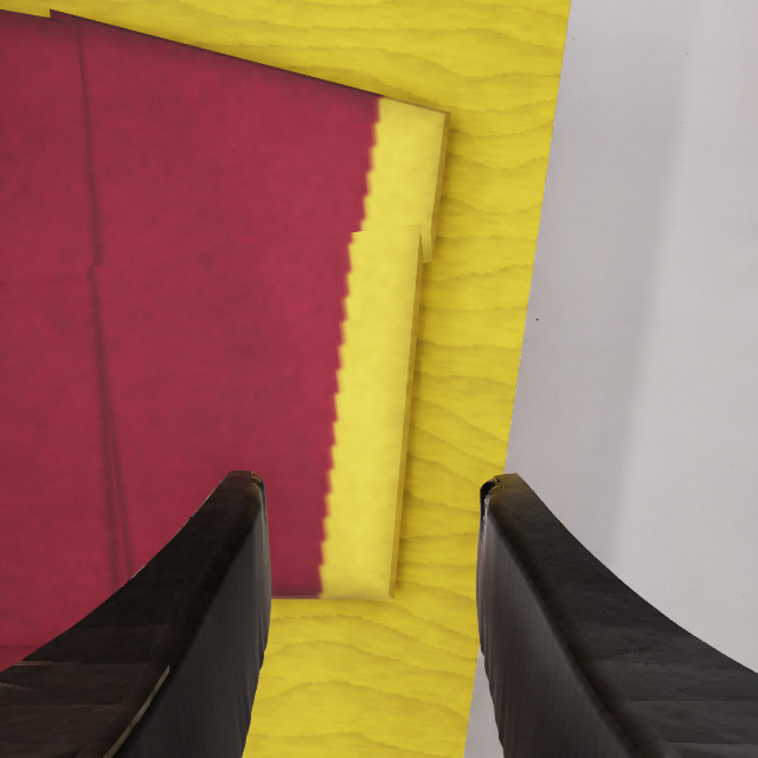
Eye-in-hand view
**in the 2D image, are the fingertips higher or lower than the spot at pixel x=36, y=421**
lower

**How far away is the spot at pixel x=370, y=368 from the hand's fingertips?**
2.0 inches

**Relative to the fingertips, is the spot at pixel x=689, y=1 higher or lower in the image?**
higher

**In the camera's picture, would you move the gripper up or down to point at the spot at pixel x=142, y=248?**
up

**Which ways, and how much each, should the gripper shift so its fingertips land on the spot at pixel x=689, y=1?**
right by 3.7 inches; up by 2.7 inches; forward by 6.6 inches

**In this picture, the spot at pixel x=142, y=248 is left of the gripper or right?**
left

